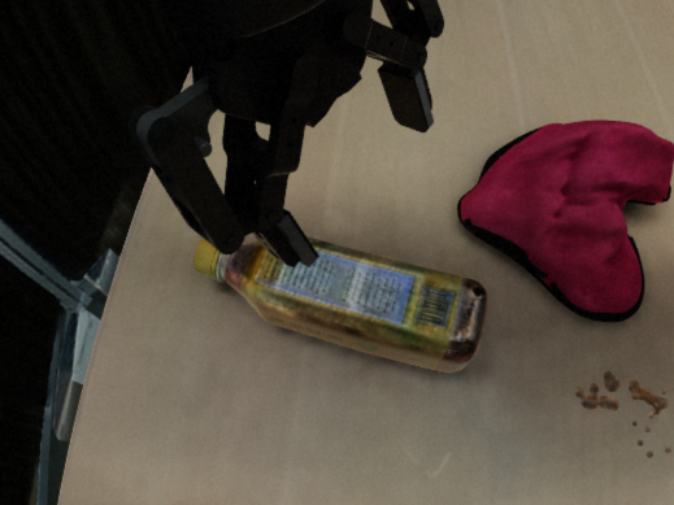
Q1. Please determine how far apart pixel (600, 20) and pixel (583, 360) are. (Unit: m) Leave out the unit.
A1. 0.441

Q2. Please determine how far apart the plastic bottle seen at (396, 321) and pixel (595, 105) are. (Unit: m) Leave out the unit.
A2. 0.341

Q3. Please determine how far apart pixel (88, 455) and pixel (44, 355) are. (Unit: m) Leave out the unit.
A3. 0.604

Q4. Please determine how far apart pixel (355, 60) and pixel (169, 201) are. (Unit: m) Leave out the unit.
A4. 0.297

Q5. Which lies at a shorter distance from the camera: pixel (600, 20) or the plastic bottle seen at (396, 321)?
A5. plastic bottle seen at (396, 321)

Q6. From where this photo was taken, how far away is pixel (355, 60) in m? Leave out the unit.
A6. 0.182

Q7. Depth of pixel (595, 105) from the viewer in m? Leave out the unit.
A7. 0.458

Q8. farther from camera: pixel (583, 360) than pixel (169, 201)?
A8. no

